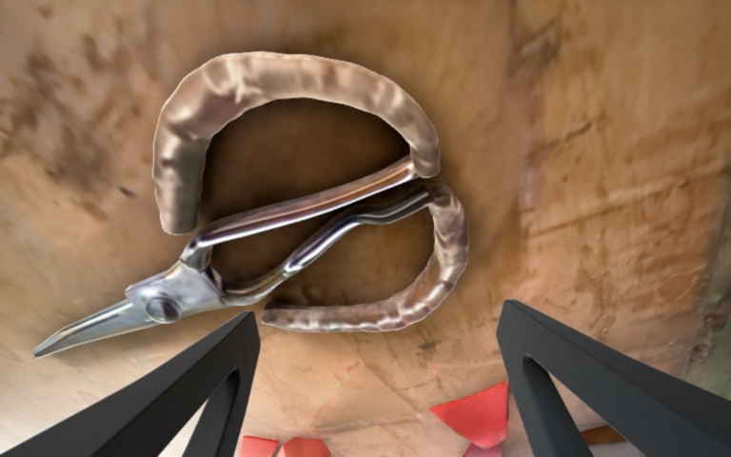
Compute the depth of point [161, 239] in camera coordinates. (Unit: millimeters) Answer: 132 millimeters
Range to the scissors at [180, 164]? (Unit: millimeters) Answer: 99 millimeters
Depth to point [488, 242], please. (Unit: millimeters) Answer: 137 millimeters
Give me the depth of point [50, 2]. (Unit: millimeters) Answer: 88 millimeters
